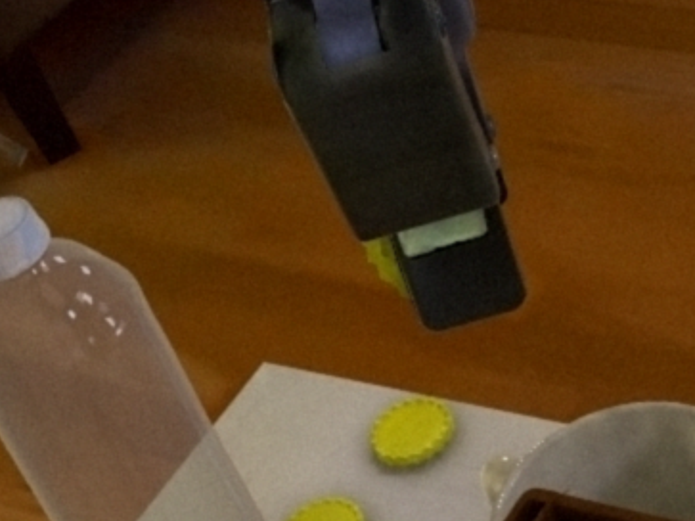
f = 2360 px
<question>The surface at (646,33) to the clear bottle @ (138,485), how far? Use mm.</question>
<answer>1468 mm</answer>
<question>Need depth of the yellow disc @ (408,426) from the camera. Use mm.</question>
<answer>898 mm</answer>
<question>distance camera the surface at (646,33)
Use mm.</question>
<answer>2171 mm</answer>
